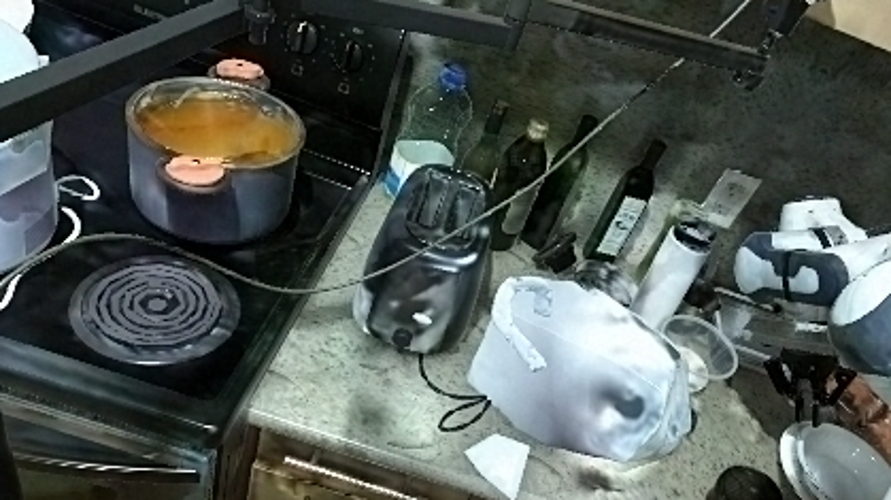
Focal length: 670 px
the white plastic bag at (587, 394)_width - 309 mm
